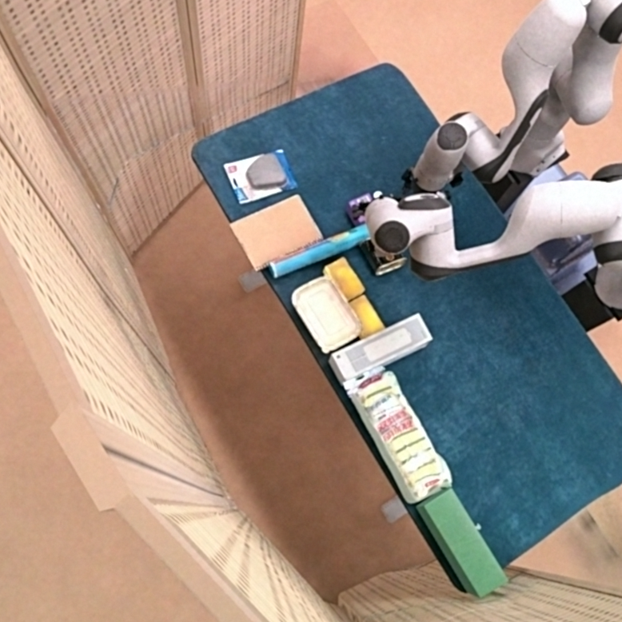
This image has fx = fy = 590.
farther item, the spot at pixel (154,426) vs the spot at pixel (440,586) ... The spot at pixel (440,586).
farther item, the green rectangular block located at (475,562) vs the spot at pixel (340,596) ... The spot at pixel (340,596).
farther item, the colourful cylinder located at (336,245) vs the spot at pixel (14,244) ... The colourful cylinder located at (336,245).
